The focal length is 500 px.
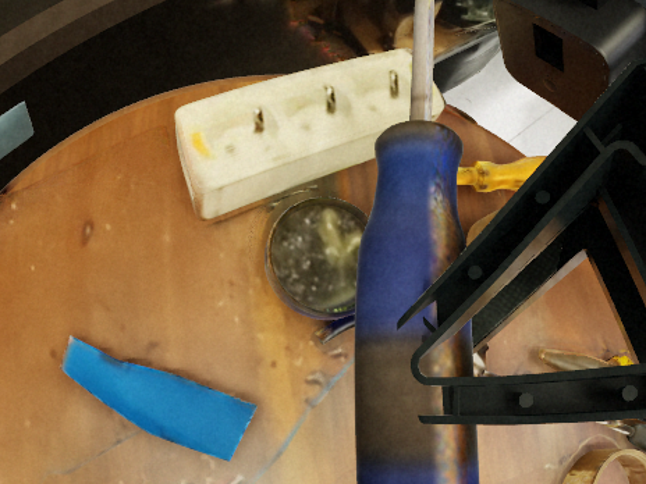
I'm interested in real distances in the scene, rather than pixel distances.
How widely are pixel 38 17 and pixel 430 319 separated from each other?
0.902 ft

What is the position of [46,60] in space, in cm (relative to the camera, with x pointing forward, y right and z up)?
(25.9, -17.1, 11.0)

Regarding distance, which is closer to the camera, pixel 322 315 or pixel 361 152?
pixel 322 315

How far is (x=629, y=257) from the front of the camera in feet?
0.256

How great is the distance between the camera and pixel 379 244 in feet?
0.345

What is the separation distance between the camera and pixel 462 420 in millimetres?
84

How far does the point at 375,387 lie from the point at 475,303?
2.6 centimetres

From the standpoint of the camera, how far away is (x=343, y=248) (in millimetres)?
281

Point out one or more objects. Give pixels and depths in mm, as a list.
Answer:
- cream power strip (237, 127): 255 mm
- brown tape roll (596, 459): 266 mm
- blue strip (151, 410): 229 mm

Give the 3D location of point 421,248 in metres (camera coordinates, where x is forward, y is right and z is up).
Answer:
(0.101, 0.020, -0.001)

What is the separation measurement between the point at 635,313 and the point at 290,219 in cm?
19.9

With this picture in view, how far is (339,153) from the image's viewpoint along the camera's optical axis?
0.281 meters

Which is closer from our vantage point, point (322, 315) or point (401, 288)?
point (401, 288)

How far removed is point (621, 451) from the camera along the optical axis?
0.862ft

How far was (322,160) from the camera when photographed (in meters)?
0.278

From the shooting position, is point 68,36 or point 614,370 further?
point 68,36

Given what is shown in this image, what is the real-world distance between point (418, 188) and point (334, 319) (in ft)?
0.562

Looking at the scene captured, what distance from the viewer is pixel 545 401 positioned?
8.1cm
